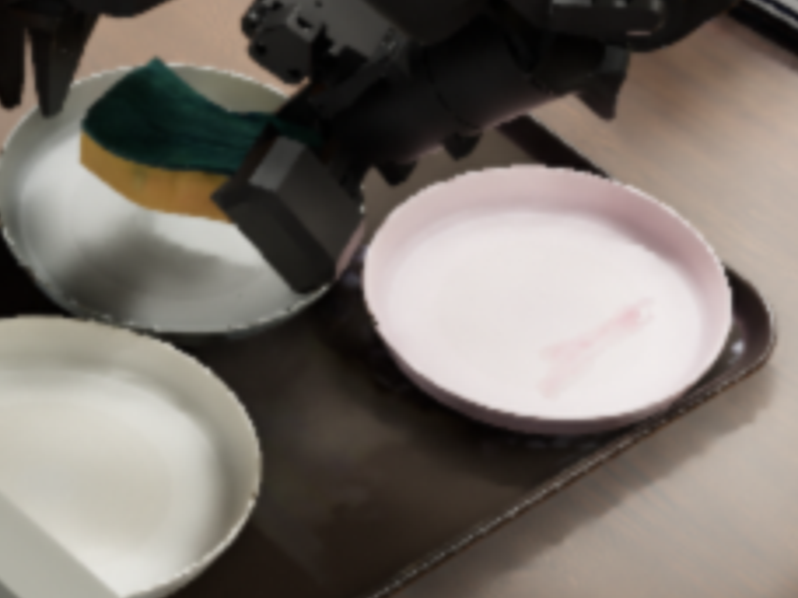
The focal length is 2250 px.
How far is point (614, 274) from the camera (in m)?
1.162
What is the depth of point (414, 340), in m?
1.107
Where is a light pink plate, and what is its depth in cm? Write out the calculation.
Pixel: (512, 253)
Edge pixels: (364, 300), (731, 300)
Size in the image = 731 - 364 = 367 px
Actual size ≈ 18.5 cm
Depth = focal length * actual size / size in the image = 2250 * 18.5 / 367 = 113.4 cm
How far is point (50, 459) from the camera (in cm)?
101.3
